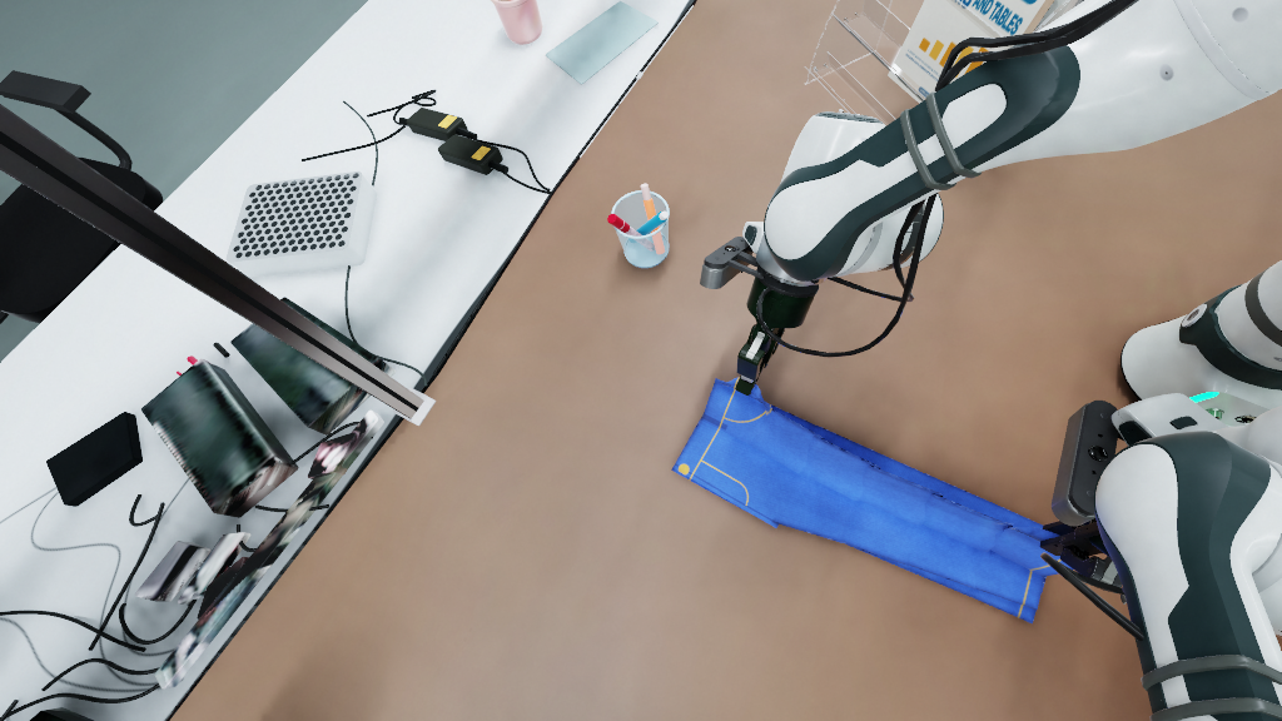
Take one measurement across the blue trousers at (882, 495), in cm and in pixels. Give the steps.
Physical span ≈ 13.8 cm
Edges: (856, 549), (899, 461)
Apparent span = √((899 − 856)² + (549 − 461)²) = 98 px
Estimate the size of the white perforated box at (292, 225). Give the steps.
Physical span ≈ 24.8 cm
Edges: (234, 232), (372, 216)
Apparent span = √((372 − 234)² + (232 − 216)²) = 139 px
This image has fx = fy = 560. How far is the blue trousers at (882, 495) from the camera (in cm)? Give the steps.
Distance from the camera = focal length × physical span / apparent span = 560 × 13.8 / 98 = 78.9 cm
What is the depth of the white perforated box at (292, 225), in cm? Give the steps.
Distance from the camera = focal length × physical span / apparent span = 560 × 24.8 / 139 = 99.9 cm
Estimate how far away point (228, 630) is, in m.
0.811
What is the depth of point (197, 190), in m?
1.178
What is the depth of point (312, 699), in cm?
75.9
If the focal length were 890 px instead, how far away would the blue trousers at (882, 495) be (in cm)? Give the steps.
Distance from the camera = focal length × physical span / apparent span = 890 × 13.8 / 98 = 125.3 cm
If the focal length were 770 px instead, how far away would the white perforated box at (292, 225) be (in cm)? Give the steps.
Distance from the camera = focal length × physical span / apparent span = 770 × 24.8 / 139 = 137.4 cm
